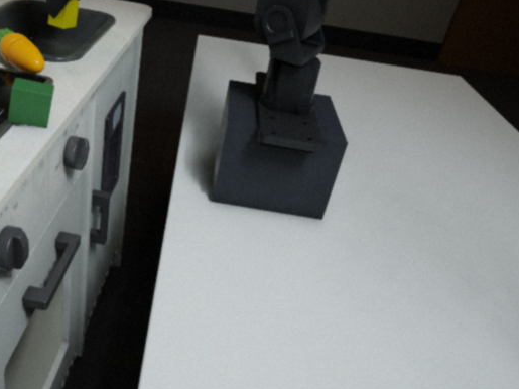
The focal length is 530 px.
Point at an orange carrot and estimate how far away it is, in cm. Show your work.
Location: (17, 53)
Edge pixels: (8, 62), (29, 41)
Size in the image = √((29 − 8)² + (62 − 41)²) = 30 px
Physical size ≈ 3.6 cm
Depth = focal length × physical size / size in the image = 530 × 3.6 / 30 = 63.6 cm
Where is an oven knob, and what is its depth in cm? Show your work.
Location: (13, 243)
Edge pixels: (8, 270), (16, 226)
Size in the image = √((16 − 8)² + (270 − 226)²) = 45 px
Physical size ≈ 3.9 cm
Depth = focal length × physical size / size in the image = 530 × 3.9 / 45 = 45.9 cm
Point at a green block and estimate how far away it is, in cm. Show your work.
Location: (22, 107)
Edge pixels: (26, 124), (34, 80)
Size in the image = √((34 − 26)² + (124 − 80)²) = 45 px
Physical size ≈ 4.5 cm
Depth = focal length × physical size / size in the image = 530 × 4.5 / 45 = 53.0 cm
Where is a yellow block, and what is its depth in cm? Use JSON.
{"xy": [65, 17], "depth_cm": 75.2}
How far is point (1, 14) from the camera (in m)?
0.83
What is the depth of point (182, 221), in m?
0.62
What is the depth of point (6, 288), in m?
0.51
